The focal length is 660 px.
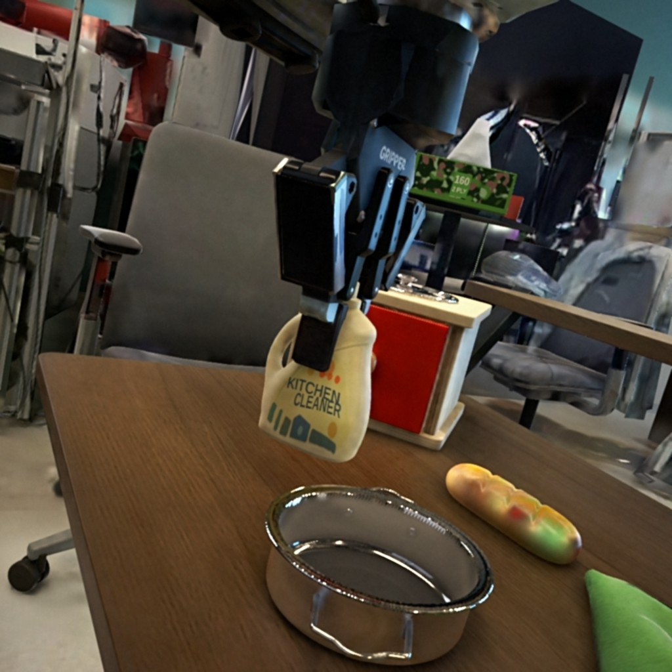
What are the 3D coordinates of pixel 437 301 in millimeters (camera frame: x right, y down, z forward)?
(85, -29, 547)

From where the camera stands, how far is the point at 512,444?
0.591 meters

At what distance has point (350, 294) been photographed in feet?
1.073

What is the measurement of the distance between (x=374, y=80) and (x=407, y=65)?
0.016m

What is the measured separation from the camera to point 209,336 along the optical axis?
1.588m

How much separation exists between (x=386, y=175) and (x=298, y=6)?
0.098 meters

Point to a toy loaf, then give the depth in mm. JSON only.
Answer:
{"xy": [561, 547], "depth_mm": 367}

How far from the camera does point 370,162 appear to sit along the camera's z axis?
308 millimetres

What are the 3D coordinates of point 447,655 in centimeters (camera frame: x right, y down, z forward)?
(4.6, 13.0, 26.7)

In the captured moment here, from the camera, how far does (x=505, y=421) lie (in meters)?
0.667

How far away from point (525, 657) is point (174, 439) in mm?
239

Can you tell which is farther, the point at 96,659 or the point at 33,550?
the point at 33,550

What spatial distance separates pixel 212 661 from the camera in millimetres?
231

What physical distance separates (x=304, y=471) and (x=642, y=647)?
0.211 meters

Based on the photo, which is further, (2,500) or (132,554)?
(2,500)

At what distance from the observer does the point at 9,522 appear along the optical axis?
1.530 m

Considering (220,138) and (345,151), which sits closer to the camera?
(345,151)

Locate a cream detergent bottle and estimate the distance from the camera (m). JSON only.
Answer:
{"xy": [291, 398], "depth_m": 0.350}

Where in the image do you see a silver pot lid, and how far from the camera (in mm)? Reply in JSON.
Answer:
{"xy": [399, 287], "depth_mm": 563}

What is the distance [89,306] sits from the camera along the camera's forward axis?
1.279 meters
